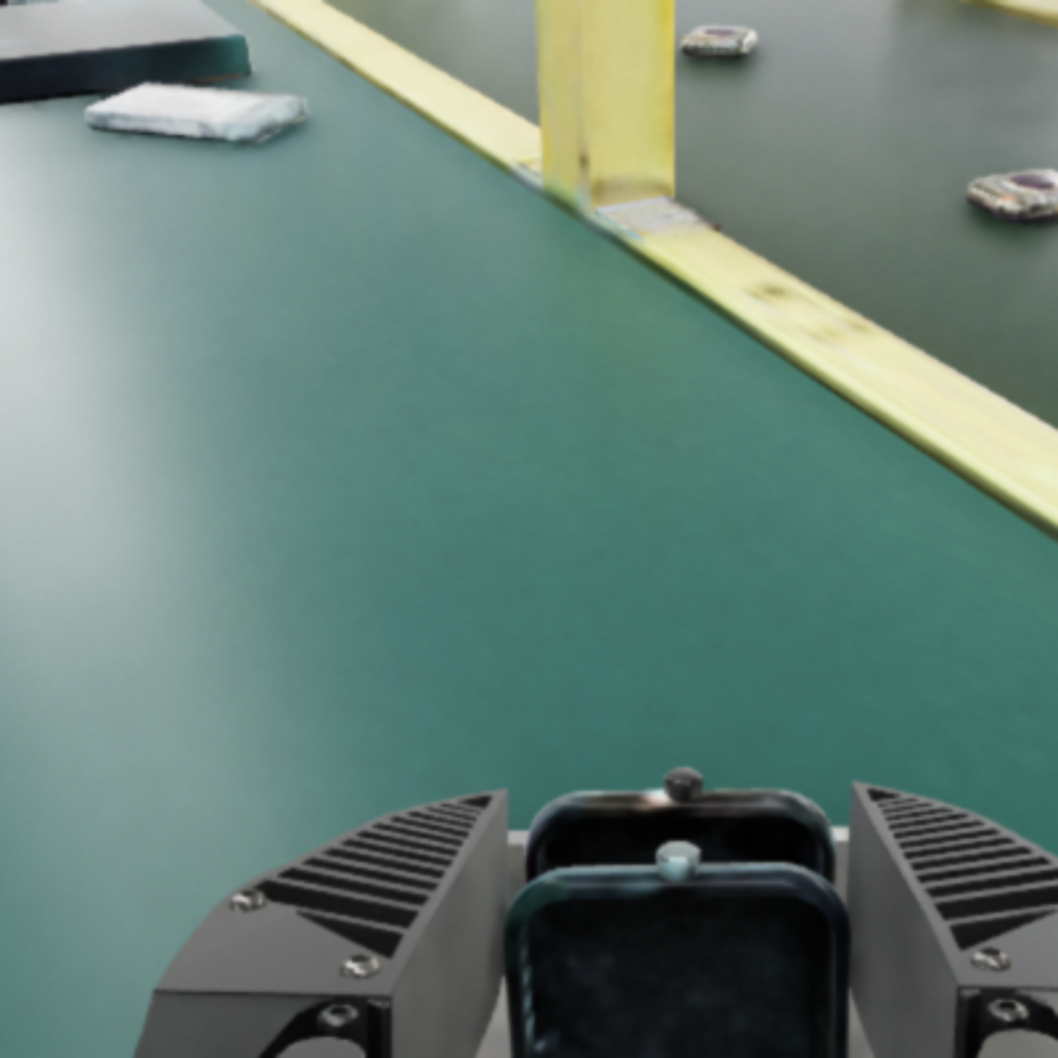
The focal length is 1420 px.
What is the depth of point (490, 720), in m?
0.290
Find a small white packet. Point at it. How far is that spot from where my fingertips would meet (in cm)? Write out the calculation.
Where the fingertips would meet: pixel (677, 872), depth ~ 19.7 cm
Small white packet: pixel (154, 115), depth ~ 64.1 cm
Ahead = object depth - fingertip depth = 64.1 - 19.7 = 44.4 cm
Right of the fingertips ~ -24.0 cm
Down from the fingertips ~ -23.4 cm
Total distance = sqrt(ahead**2 + right**2 + down**2) = sqrt(44.4**2 + (-24.0)**2 + (-23.4)**2) = 55.6 cm
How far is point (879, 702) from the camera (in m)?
0.296
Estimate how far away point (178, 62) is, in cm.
71.9
